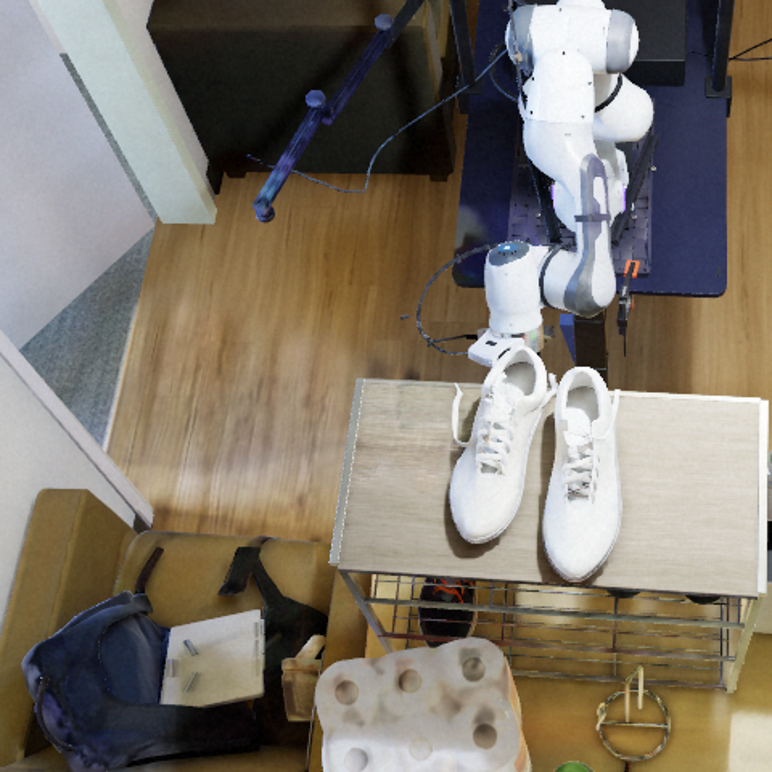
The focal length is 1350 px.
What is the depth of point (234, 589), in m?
2.890
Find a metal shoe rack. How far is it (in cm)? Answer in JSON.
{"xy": [404, 446], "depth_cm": 203.6}
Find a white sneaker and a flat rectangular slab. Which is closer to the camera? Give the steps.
White sneaker: at (512, 425), depth ≈ 193.3 cm
Flat rectangular slab: at (227, 668), depth ≈ 271.4 cm
Compare the depths: 193.3 < 271.4
Closer: white sneaker
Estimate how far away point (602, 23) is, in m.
2.188
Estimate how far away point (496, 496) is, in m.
1.936
